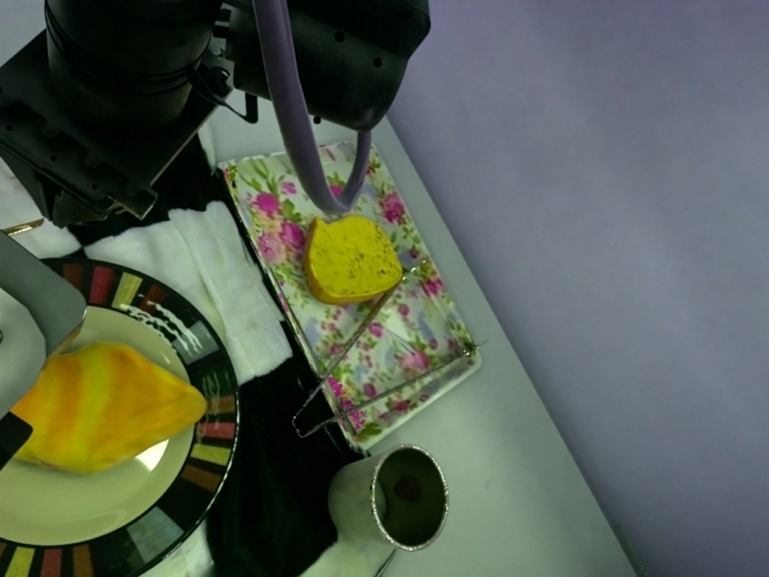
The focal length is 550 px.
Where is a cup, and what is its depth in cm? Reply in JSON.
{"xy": [352, 499], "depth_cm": 43.2}
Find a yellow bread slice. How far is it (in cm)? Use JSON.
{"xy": [343, 266], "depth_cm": 54.5}
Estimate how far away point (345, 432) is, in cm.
49.9
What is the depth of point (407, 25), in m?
0.191
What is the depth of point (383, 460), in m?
0.424
